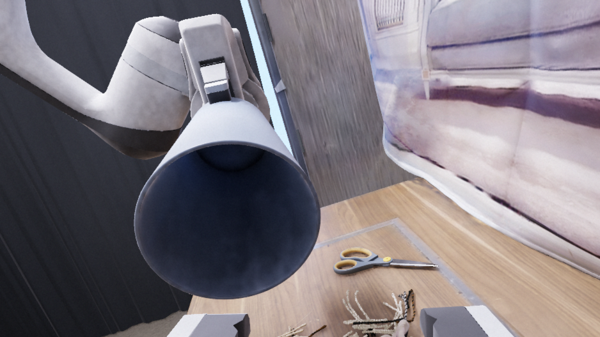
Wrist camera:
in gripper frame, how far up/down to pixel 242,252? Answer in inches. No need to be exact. down 1in
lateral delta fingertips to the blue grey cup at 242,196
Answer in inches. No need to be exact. left 3in
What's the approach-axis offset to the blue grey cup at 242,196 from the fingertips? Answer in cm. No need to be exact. 21cm
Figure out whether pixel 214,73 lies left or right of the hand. left
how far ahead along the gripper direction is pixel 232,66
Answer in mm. 250mm
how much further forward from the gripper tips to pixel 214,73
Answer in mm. 228mm
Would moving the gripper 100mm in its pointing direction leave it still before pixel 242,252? yes
